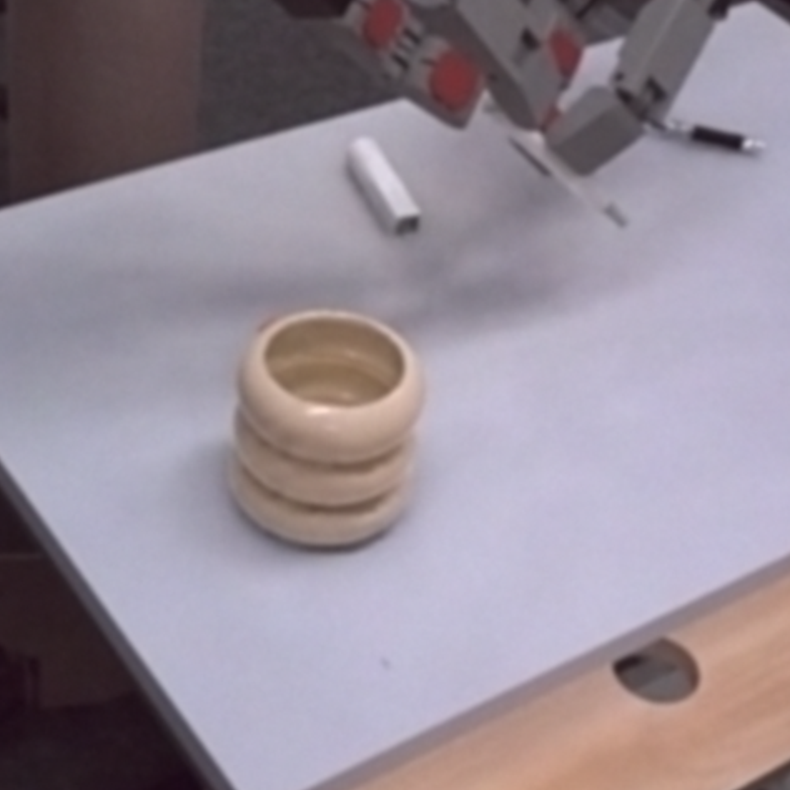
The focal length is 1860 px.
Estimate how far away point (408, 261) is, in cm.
124.5
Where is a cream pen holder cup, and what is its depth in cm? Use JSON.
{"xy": [350, 466], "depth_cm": 99.3}
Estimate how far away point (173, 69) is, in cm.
148.1
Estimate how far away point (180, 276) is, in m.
1.21
